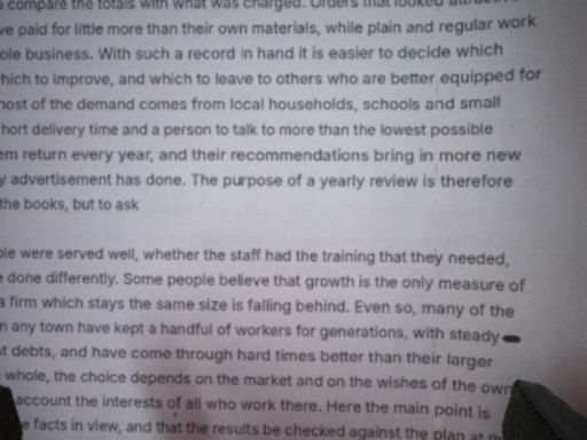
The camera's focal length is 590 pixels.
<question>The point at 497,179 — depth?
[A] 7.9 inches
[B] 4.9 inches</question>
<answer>[B] 4.9 inches</answer>
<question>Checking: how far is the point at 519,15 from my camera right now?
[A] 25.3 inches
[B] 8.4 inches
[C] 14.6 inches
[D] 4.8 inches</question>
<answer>[D] 4.8 inches</answer>
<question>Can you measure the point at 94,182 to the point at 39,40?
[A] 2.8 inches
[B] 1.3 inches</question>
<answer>[B] 1.3 inches</answer>
